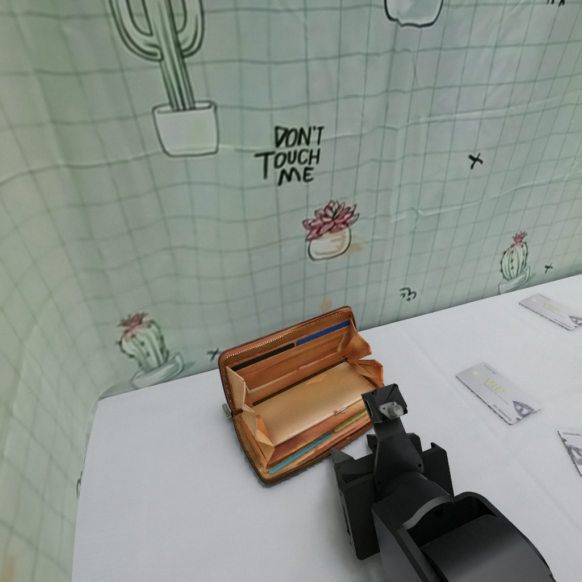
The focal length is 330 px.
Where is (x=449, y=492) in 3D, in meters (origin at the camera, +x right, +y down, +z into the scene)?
(0.143, 0.181, 0.300)

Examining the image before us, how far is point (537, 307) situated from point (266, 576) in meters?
0.564

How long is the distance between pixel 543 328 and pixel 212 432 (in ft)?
1.718

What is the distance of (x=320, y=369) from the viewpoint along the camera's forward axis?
47.0 centimetres

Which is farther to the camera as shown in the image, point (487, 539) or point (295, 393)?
point (295, 393)

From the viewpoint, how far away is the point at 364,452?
0.385 m

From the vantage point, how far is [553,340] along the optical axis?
19.87 inches

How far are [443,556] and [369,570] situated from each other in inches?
5.11

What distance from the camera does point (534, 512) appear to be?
1.058 ft

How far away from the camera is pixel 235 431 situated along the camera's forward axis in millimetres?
407

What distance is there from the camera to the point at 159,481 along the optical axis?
1.232ft

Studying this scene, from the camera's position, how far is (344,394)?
0.431 m

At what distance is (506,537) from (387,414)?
0.098 m

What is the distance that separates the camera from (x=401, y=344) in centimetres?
52.3

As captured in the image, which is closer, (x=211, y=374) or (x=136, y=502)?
(x=136, y=502)

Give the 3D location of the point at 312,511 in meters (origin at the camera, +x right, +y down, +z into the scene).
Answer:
(0.022, 0.223, 0.338)

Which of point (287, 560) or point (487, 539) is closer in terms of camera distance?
point (487, 539)
